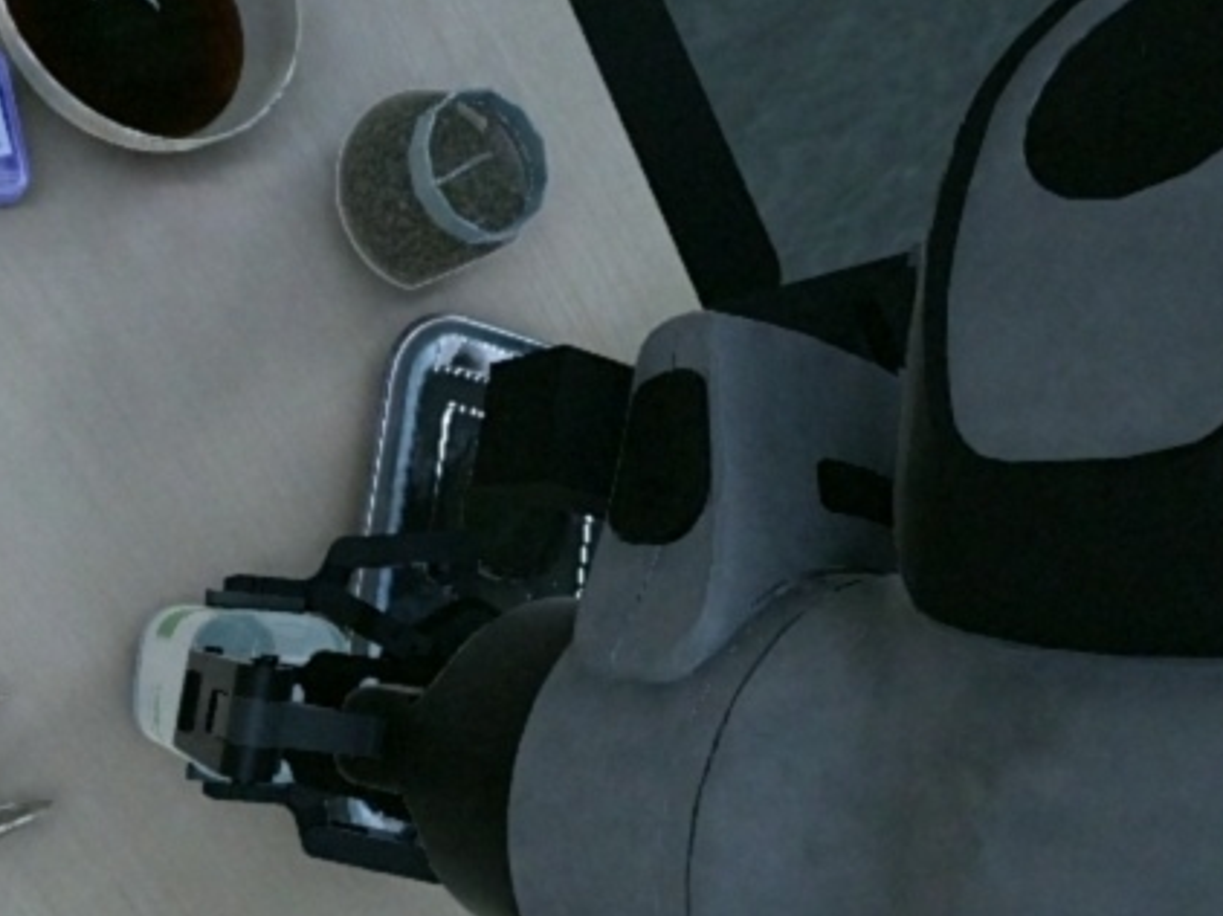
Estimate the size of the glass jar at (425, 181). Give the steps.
Physical size ≈ 9.1 cm
Edges: (342, 220), (536, 130)
Size in pixels = √((536 - 342)² + (220 - 130)²) = 214 px
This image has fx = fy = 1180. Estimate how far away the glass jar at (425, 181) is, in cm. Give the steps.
Depth = focal length × physical size / size in pixels = 1180 × 9.1 / 214 = 50.2 cm
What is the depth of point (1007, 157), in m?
0.144
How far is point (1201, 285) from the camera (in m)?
0.117
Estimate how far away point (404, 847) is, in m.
0.448
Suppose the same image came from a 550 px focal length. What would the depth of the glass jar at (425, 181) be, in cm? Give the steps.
Depth = focal length × physical size / size in pixels = 550 × 9.1 / 214 = 23.4 cm
